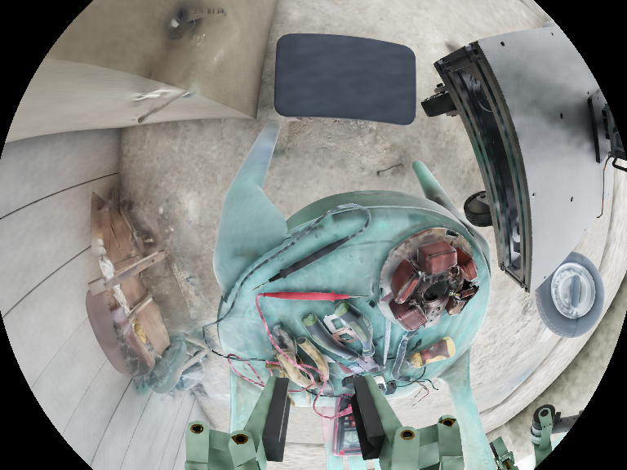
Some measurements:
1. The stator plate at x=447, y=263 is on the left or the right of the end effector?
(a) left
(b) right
(b) right
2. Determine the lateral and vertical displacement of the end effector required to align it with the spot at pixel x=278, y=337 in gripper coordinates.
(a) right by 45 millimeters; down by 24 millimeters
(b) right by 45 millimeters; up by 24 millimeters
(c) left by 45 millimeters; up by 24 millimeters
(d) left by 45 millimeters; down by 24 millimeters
(d) left by 45 millimeters; down by 24 millimeters
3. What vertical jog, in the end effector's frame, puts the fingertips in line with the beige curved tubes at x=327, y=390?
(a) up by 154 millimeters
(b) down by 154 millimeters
(b) down by 154 millimeters
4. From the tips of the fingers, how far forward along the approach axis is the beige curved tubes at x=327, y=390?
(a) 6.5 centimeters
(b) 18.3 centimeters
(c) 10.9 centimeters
(b) 18.3 centimeters
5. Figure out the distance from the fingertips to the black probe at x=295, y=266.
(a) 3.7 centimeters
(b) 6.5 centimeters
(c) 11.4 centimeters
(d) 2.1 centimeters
(c) 11.4 centimeters
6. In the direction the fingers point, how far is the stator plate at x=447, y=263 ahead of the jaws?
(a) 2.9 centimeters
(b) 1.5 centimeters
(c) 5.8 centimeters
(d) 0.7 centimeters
(c) 5.8 centimeters
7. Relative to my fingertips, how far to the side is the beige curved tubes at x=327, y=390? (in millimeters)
right by 18 millimeters
